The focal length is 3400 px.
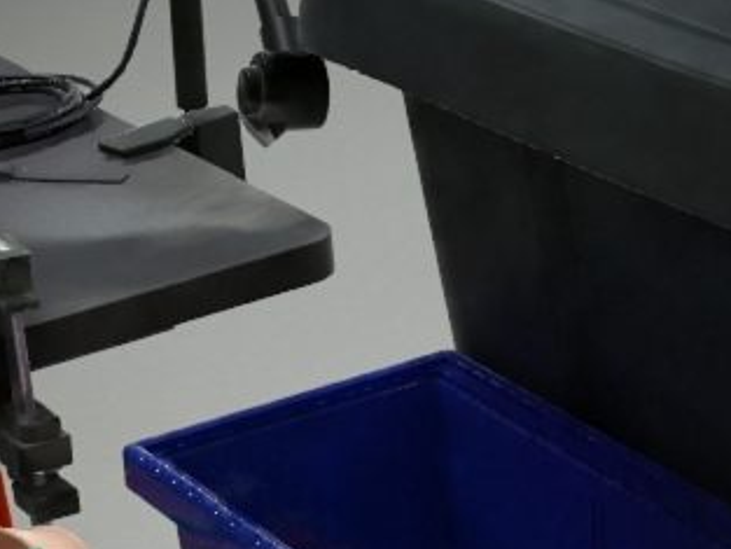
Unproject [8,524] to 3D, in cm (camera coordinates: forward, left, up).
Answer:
(165.6, 17.3, -12.1)

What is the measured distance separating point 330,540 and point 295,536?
1.5 centimetres

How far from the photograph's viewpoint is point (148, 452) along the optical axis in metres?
1.190

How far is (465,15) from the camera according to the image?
1.117 metres

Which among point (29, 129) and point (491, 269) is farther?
point (29, 129)

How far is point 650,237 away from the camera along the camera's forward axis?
3.660 feet

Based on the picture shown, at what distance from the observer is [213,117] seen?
1807 mm

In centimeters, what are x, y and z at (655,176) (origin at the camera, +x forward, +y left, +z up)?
(102.7, -8.7, 3.0)

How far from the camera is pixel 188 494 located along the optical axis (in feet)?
3.766

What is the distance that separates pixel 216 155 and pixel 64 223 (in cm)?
14.2

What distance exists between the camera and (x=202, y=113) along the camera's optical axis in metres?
1.816

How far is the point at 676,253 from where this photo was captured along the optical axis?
1105 mm

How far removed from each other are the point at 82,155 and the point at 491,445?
24.47 inches

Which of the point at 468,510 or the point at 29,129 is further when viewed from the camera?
the point at 29,129

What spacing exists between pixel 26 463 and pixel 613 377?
1.490 ft

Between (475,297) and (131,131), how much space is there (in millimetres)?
594

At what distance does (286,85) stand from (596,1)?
22.50 inches

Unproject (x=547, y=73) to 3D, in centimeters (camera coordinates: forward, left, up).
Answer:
(107.5, -5.8, 6.3)

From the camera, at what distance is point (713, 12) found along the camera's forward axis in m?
1.086

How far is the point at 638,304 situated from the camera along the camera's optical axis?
3.731ft
